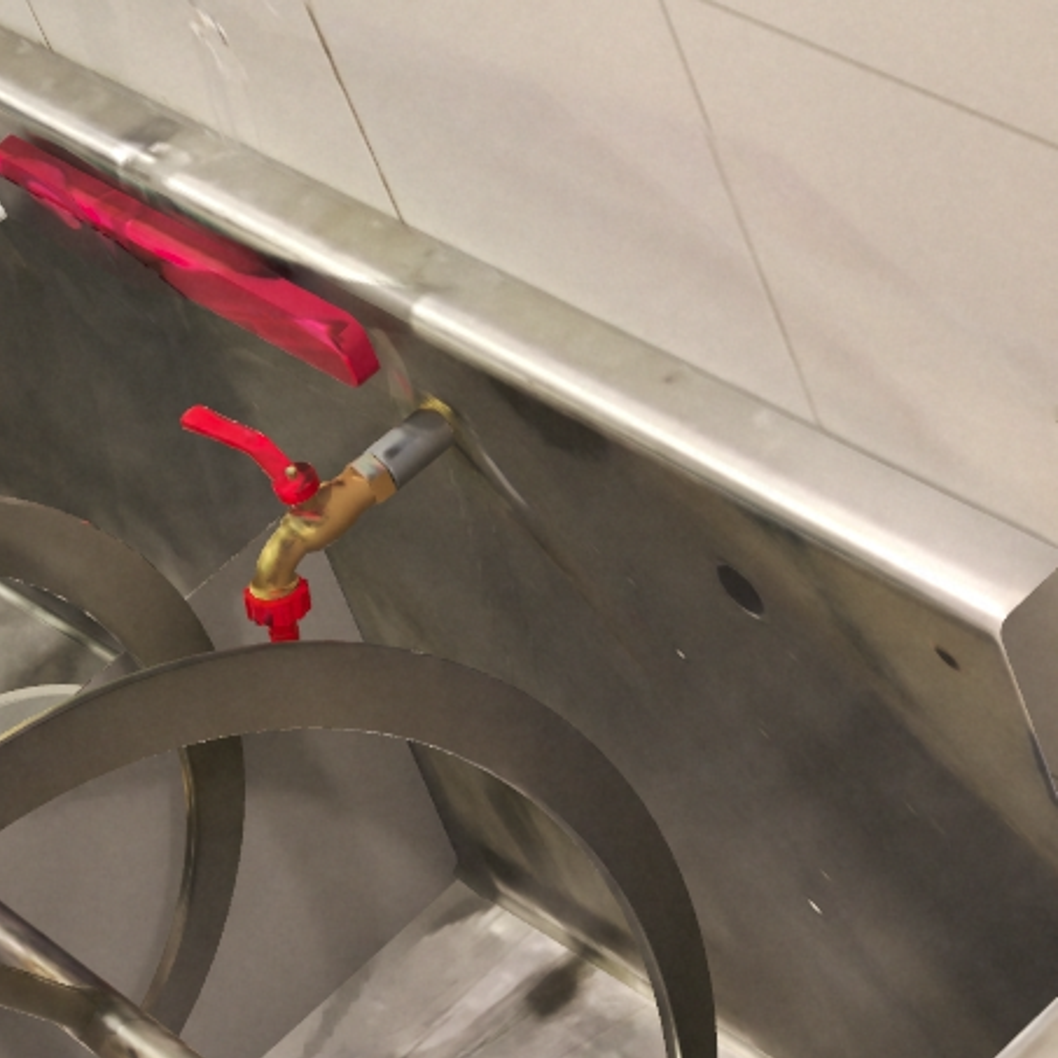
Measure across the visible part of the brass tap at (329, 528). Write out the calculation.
Real span: about 14.0 cm
Endpoints: (254, 622), (427, 406)
Span in pixels = sqrt((427 - 254)^2 + (622 - 406)^2) = 277 px
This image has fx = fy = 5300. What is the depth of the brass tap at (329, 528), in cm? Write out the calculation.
Depth = focal length * real span / span in pixels = 5300 * 14.0 / 277 = 267.9 cm
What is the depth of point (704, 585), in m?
2.537
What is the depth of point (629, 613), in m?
2.636
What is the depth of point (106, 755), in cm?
249.2
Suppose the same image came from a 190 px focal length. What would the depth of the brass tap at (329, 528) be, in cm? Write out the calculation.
Depth = focal length * real span / span in pixels = 190 * 14.0 / 277 = 9.6 cm
